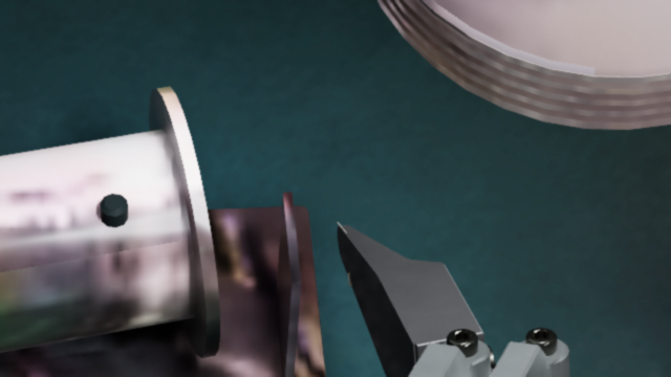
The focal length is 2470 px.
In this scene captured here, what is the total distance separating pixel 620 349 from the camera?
0.575 m

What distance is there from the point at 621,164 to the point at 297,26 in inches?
3.53

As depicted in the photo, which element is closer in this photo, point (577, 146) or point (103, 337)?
point (103, 337)

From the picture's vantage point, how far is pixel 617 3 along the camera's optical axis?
289 millimetres

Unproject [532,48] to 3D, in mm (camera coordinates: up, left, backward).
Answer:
(16, -23, -290)

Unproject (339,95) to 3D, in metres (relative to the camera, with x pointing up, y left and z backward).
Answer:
(0.023, -0.001, -0.614)

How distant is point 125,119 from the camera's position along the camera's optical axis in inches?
23.87

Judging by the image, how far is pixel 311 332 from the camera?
565 mm

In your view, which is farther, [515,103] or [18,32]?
[18,32]

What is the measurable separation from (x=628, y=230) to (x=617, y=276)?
14 mm

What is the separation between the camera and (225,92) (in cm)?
61.3

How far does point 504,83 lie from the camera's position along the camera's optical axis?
30.0 cm

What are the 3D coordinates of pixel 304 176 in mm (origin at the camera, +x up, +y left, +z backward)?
(3, 8, -599)

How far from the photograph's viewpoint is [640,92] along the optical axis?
294 millimetres

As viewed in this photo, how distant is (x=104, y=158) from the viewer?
524mm

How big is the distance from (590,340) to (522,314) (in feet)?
0.056

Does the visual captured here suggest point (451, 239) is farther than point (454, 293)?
Yes

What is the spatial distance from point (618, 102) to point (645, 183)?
309mm

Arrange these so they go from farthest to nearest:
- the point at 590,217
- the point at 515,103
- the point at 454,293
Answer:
1. the point at 590,217
2. the point at 454,293
3. the point at 515,103

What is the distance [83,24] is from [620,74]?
0.349 meters

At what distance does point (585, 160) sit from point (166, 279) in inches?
5.21

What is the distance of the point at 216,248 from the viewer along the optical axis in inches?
22.72

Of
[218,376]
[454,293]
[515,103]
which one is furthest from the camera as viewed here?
[218,376]
